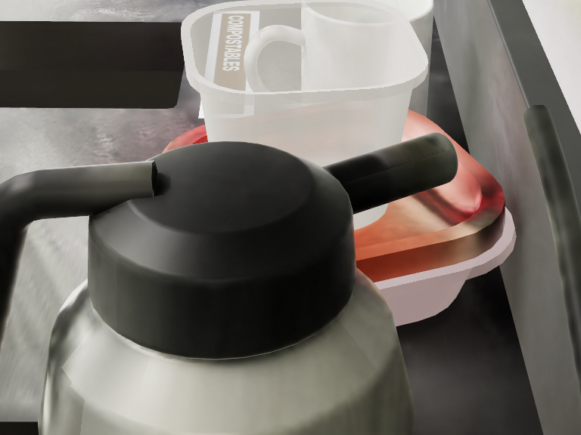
Q1. what's the real distance pixel (48,78) to pixel (398,174)
Tell me briefly.
A1. Around 697 millimeters.

Q2. Would you say pixel (104,96) is behind pixel (288,339), depth-wise, from the camera's view? Answer yes or no.
A2. Yes

Q3. what's the real distance pixel (409,269) to pixel (291,351)
Answer in a sentence.
A3. My estimate is 187 millimeters.

Q4. How far off is pixel (288,339) from pixel (104,96)? Tell me briefly.
A4. About 725 millimeters apart.

Q5. In this image, which is closer: pixel (48,78) or pixel (398,174)? Answer in a sentence.
A5. That's pixel (398,174).

Q6. I want to know how far pixel (291,351) is from the camera. Answer in a sentence.
A6. It's 364 millimeters away.

Q7. hey which is further back, pixel (409,269) or pixel (313,306)
Tell me briefly.
A7. pixel (409,269)

